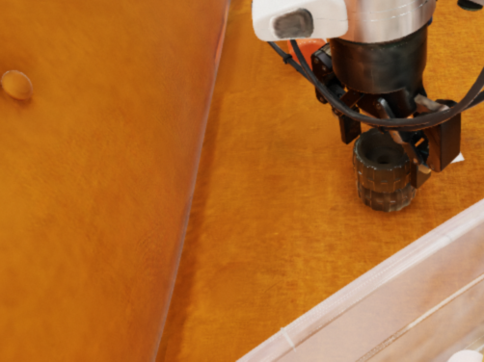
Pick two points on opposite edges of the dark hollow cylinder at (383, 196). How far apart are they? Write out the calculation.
Physical size ≈ 5.5 cm
Edge pixels: (357, 195), (413, 198)
Apparent size = √((413 − 357)² + (198 − 195)²) = 56 px
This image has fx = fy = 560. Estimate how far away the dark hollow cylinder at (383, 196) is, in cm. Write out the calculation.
Depth = focal length × physical size ÷ apparent size = 560 × 5.5 ÷ 56 = 55.0 cm
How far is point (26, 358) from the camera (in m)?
0.33
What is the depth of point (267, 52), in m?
0.75
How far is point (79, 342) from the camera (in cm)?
36.2
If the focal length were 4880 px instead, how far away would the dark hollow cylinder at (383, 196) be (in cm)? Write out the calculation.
Depth = focal length × physical size ÷ apparent size = 4880 × 5.5 ÷ 56 = 479.3 cm
